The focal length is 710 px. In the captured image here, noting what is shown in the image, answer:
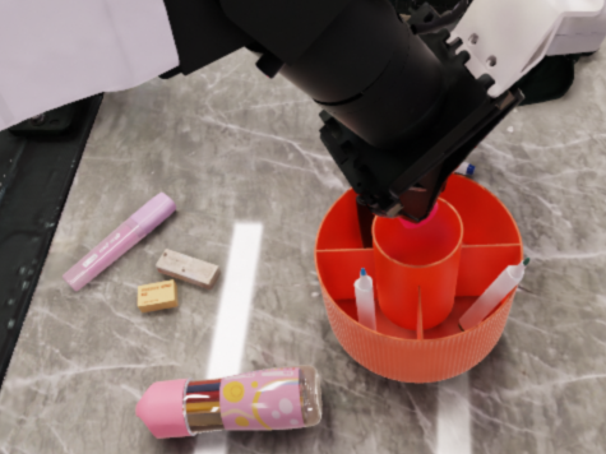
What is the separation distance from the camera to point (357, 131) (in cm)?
35.9

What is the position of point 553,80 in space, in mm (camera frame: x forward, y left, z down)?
(693, -247, -144)

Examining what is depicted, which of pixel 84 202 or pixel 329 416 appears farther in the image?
pixel 84 202

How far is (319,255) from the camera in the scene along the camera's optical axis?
52.0cm

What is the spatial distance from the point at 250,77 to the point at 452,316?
1.187 ft

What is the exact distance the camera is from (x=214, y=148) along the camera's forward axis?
0.71 meters

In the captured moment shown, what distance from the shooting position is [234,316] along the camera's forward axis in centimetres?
60.2

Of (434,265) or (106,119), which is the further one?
(106,119)

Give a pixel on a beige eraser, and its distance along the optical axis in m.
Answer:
(189,272), 0.619 m

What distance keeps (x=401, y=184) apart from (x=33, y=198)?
460 mm

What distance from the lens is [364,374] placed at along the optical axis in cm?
55.8

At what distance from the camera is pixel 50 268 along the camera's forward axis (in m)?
0.66

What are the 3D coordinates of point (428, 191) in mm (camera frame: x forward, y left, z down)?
(434, -77, -22)

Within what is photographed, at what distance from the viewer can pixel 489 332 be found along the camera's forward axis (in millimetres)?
490

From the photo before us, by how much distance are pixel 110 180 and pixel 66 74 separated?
0.49 meters

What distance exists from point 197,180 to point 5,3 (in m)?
0.49

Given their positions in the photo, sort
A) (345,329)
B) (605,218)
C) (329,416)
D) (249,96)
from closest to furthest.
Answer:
(345,329), (329,416), (605,218), (249,96)

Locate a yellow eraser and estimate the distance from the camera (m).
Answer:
(162, 299), 0.606 m

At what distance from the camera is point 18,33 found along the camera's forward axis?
0.21 m
